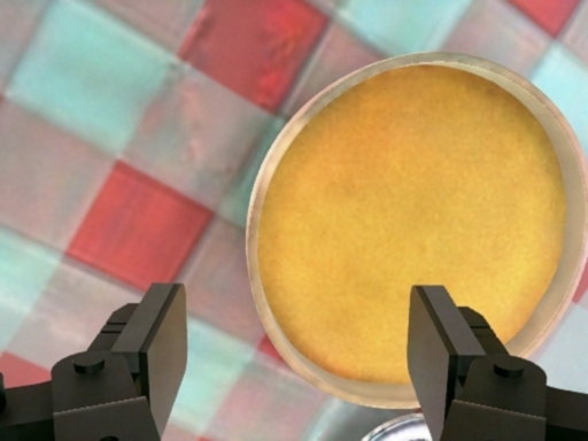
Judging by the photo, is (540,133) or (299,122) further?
(540,133)

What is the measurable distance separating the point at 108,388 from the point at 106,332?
33 millimetres

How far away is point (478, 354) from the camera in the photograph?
117 mm

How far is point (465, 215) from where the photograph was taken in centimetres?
22.2

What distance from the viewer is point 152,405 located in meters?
0.121

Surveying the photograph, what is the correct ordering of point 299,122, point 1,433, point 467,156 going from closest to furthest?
point 1,433, point 299,122, point 467,156

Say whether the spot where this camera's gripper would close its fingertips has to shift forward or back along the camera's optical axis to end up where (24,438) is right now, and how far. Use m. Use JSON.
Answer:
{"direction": "back", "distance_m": 0.049}

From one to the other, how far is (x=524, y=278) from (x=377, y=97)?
86mm

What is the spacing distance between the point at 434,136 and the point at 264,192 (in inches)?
2.35

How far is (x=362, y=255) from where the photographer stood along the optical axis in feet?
0.711

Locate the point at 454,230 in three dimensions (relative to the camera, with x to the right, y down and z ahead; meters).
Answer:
(0.054, 0.003, 0.223)

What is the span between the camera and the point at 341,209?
211 mm

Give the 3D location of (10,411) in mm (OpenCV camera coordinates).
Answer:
(-45, 30, 105)

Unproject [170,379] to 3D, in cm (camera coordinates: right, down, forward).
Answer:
(-2.5, 3.3, 13.7)

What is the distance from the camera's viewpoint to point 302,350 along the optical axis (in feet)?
0.722

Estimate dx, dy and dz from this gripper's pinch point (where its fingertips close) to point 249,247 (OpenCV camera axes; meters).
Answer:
(-0.014, -0.017, 0.045)

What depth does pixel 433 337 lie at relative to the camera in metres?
0.129

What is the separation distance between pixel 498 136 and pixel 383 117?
1.64 inches

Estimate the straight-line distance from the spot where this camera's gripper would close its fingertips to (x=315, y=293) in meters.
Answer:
0.065

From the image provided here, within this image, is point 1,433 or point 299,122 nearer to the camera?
point 1,433

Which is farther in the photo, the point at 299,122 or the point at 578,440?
the point at 299,122

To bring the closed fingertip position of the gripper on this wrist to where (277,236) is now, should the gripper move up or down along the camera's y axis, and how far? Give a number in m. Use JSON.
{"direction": "up", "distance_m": 0.020}

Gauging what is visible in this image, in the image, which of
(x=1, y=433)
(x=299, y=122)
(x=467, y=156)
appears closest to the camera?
(x=1, y=433)

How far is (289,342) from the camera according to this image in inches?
8.57

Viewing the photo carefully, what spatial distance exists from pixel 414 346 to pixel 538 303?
0.109 metres

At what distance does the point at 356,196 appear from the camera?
0.211 meters

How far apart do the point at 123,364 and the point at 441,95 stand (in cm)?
13.9
